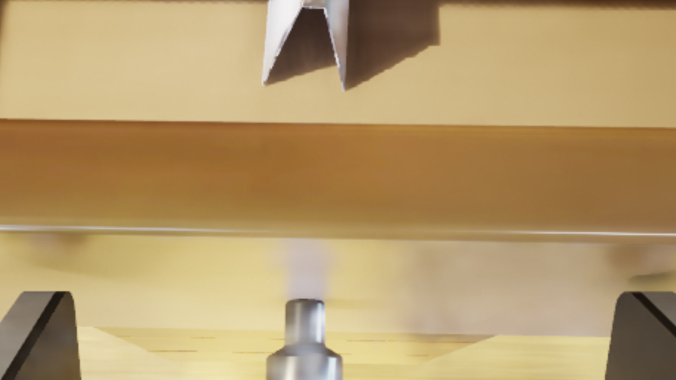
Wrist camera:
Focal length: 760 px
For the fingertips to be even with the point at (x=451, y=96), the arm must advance 0.10m.
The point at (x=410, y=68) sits 0.11m from the gripper's fingertips.
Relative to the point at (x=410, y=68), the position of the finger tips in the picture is lower.
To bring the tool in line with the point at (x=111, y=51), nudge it left.
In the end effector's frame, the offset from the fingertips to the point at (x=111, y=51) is 0.06m left, 0.03m up and 0.11m forward.
